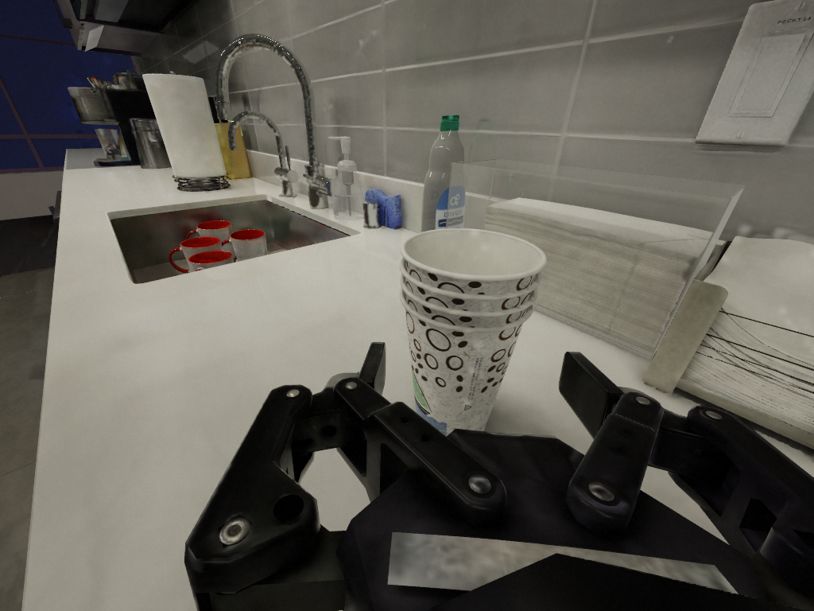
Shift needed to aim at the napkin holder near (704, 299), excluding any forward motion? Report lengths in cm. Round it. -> Move 20 centimetres to the right and 0 centimetres up to align with the napkin holder near (704, 299).
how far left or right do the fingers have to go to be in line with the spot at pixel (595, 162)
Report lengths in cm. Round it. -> My estimate is 21 centimetres to the right.
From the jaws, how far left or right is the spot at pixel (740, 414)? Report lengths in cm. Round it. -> For the spot at pixel (740, 414): 24 centimetres to the right.
